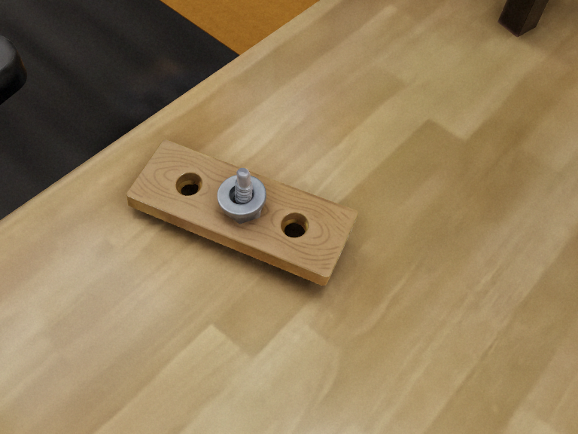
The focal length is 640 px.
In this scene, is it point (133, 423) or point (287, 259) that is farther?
point (287, 259)

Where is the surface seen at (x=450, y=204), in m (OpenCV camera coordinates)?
(0.091, -0.007, 0.359)

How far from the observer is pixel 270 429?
0.935 ft

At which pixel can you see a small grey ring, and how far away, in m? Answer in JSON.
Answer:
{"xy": [226, 189], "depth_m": 0.315}

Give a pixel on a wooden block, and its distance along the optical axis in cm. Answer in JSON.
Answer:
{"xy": [327, 215], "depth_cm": 31.9}

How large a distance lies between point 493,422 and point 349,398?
6.7cm

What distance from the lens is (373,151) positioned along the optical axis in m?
0.376

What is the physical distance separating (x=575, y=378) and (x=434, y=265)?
0.086 m

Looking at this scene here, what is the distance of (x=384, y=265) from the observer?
0.335 meters

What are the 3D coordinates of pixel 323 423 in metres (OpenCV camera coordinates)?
(0.016, 0.093, 0.288)

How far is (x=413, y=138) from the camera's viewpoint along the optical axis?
1.259ft

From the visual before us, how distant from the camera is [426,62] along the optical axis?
0.420 m

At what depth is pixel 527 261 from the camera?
0.342 m

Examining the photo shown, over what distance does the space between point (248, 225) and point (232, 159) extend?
62 mm

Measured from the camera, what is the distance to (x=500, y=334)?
31.8 centimetres

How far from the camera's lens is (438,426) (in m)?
0.291

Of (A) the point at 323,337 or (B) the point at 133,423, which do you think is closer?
(B) the point at 133,423

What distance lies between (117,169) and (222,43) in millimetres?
1157

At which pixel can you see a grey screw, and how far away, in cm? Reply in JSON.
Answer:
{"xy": [244, 184], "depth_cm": 29.8}

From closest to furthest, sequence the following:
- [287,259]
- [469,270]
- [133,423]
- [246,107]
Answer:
[133,423] → [287,259] → [469,270] → [246,107]
